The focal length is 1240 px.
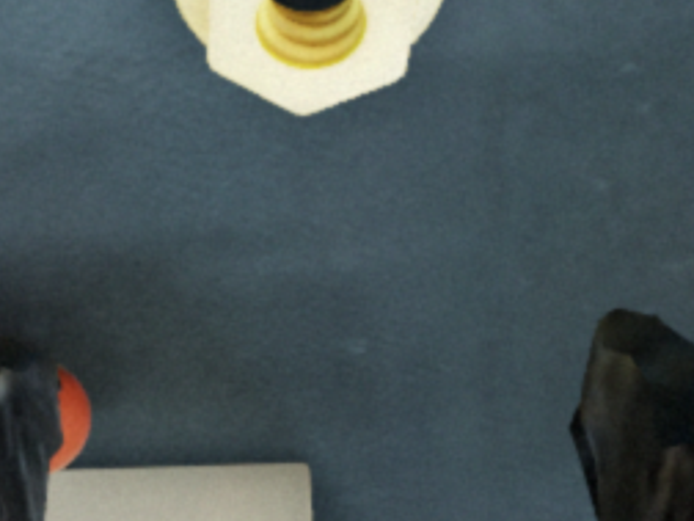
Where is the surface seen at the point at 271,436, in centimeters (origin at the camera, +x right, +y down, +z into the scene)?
(-1.4, 3.2, 22.6)

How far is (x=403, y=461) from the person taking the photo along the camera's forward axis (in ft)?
0.763

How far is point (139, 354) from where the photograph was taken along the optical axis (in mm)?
207

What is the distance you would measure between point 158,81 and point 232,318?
0.161 ft

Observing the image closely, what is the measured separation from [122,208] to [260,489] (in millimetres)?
68

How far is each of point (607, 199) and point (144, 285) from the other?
72 mm

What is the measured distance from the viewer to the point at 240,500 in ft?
0.737

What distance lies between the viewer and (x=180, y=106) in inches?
6.68

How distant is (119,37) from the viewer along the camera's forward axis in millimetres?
161

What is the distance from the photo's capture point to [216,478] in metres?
0.228

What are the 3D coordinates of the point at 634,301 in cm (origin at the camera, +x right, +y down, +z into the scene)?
(4.6, 0.7, 20.2)

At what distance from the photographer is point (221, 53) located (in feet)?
0.483

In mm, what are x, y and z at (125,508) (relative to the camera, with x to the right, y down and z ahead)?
(-41, 45, 223)

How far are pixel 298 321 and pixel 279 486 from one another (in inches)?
1.57

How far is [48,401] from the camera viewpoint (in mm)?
116

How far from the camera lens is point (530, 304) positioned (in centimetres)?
20.2
